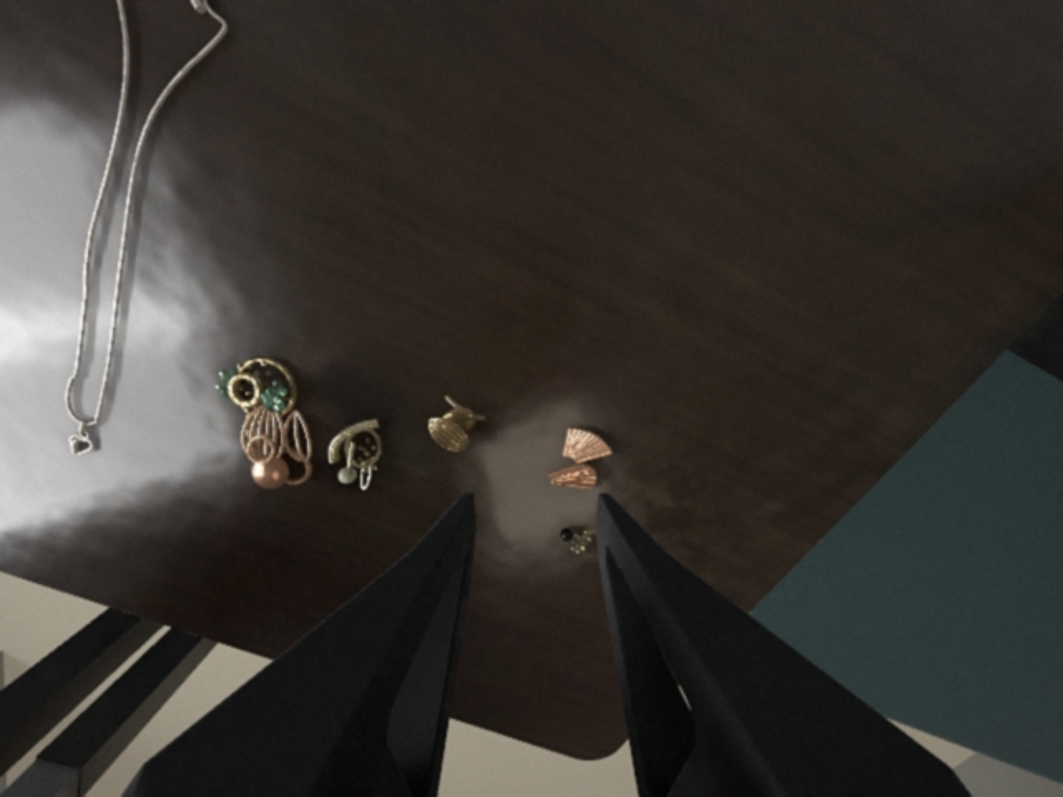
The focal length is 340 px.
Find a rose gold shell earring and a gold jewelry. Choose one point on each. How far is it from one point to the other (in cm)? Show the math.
Rose gold shell earring: at (585, 447), depth ≈ 15.7 cm
Gold jewelry: at (344, 477), depth ≈ 15.9 cm
Difference across the image ≈ 11.2 cm
Depth difference = 15.9 - 15.7 = 0.2 cm
Distance = √(difference across the image² + depth difference²) = √(11.2² + 0.2²) = 11.2 cm
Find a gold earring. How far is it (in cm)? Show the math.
Location: (460, 420)
Edge pixels: (440, 446), (464, 408)
Size in the image = √((464 - 440)² + (446 - 408)²) = 45 px
Actual size ≈ 2.1 cm
Depth = focal length × actual size / size in the image = 340 × 2.1 / 45 = 15.9 cm
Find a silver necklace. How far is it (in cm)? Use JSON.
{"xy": [151, 117], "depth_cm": 12.0}
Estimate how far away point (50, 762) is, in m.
0.402
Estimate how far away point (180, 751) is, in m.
0.036
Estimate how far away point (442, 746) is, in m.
0.076
